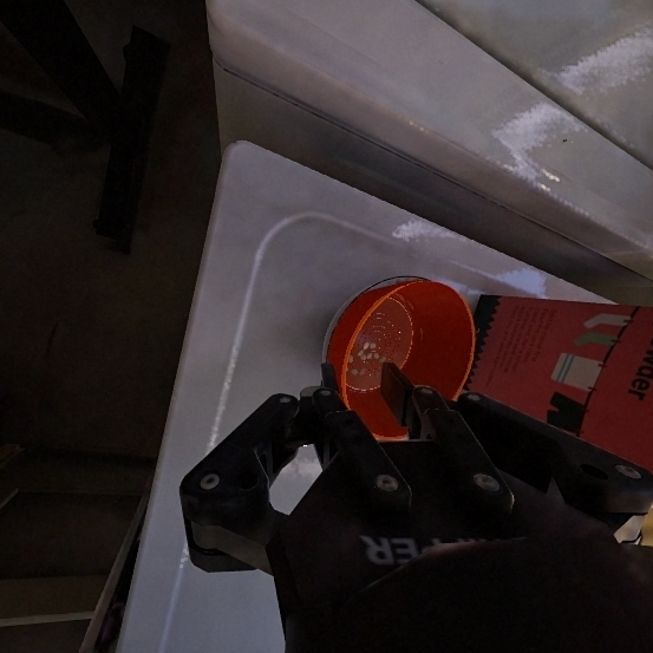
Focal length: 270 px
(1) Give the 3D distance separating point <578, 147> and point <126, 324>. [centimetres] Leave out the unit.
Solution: 121.3
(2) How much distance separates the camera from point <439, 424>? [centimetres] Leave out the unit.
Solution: 9.5
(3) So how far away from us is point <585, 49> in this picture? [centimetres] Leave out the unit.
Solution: 28.7
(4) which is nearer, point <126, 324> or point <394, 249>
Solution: point <394, 249>
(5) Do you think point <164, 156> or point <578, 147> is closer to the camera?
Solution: point <578, 147>
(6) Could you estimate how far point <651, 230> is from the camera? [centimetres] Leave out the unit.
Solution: 36.3
